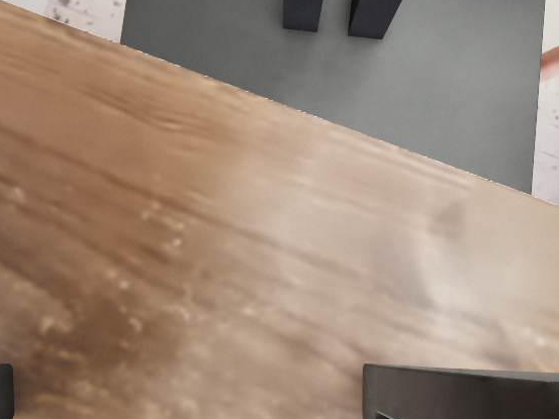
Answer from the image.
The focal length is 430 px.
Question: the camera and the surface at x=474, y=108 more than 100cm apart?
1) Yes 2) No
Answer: 2

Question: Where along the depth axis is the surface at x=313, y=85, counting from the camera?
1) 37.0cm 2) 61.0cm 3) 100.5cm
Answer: 2

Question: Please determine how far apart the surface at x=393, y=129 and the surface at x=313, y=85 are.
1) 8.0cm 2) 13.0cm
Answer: 2

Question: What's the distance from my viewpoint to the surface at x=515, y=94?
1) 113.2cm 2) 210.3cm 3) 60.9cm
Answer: 3

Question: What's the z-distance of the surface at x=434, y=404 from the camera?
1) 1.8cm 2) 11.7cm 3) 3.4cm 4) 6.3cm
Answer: 4

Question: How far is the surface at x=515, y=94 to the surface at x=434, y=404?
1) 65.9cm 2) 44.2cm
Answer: 1

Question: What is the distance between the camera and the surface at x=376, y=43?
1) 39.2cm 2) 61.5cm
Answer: 2

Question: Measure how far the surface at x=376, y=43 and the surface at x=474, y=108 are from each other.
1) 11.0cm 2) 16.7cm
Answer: 2

